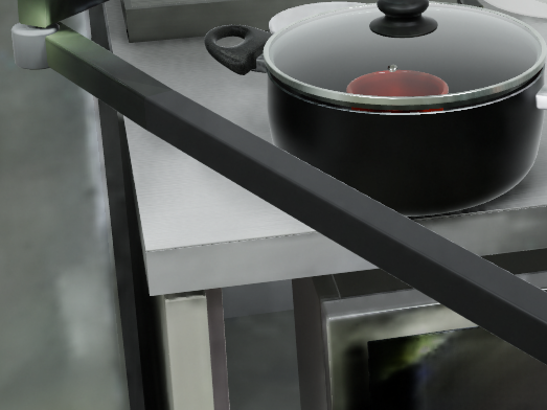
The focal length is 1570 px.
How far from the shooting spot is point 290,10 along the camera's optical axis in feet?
5.299

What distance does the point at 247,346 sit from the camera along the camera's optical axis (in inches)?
77.44

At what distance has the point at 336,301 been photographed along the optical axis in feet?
4.654

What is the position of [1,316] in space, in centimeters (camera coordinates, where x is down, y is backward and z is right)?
(9.0, -130.2, -21.9)

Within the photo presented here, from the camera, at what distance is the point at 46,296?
1.308 m

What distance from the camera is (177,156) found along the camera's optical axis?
1460mm

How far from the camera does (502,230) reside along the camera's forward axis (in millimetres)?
1336

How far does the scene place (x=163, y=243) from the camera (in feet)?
4.269

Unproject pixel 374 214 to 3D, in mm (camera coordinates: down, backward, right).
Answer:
(5, -759, 49)

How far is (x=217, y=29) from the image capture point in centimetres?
144.0
